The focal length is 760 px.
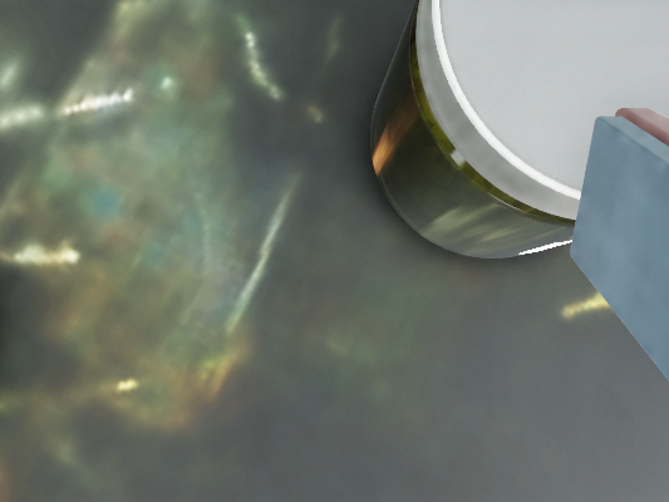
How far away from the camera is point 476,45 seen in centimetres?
14.0

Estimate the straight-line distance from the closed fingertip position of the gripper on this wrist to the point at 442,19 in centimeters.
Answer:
5.0

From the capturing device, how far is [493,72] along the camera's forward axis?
0.460 ft

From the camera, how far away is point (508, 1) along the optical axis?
0.464ft

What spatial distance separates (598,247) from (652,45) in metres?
0.066

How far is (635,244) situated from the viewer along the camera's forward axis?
0.085 metres

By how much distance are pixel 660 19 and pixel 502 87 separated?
0.107 feet

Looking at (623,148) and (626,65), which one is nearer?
(623,148)

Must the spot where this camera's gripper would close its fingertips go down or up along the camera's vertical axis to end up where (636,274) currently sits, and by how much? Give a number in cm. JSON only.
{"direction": "down", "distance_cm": 1.7}

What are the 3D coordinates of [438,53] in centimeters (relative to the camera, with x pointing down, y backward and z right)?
(-3.6, -14.1, 1.9)

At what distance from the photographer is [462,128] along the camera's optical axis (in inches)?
5.78

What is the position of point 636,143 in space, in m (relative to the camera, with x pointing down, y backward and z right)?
(-0.012, -0.085, 0.033)

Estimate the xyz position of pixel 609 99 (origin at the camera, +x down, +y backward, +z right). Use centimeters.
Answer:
(-2.8, -14.1, 5.0)

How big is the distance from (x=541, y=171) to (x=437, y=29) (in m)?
0.032

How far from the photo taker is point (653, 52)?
0.142 meters

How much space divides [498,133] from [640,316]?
0.063m

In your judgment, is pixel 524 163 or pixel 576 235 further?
pixel 524 163

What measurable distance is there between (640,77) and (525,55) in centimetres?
2.2

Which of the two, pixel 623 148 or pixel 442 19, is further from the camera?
pixel 442 19

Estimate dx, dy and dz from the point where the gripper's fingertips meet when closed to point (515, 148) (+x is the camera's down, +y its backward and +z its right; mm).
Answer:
(-4, -30, 39)

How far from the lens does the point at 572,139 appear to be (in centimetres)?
14.0

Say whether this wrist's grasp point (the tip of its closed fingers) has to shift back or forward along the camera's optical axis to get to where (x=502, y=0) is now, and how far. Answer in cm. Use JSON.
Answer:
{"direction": "forward", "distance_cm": 3.2}

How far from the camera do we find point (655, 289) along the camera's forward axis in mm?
80

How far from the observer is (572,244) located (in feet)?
0.338
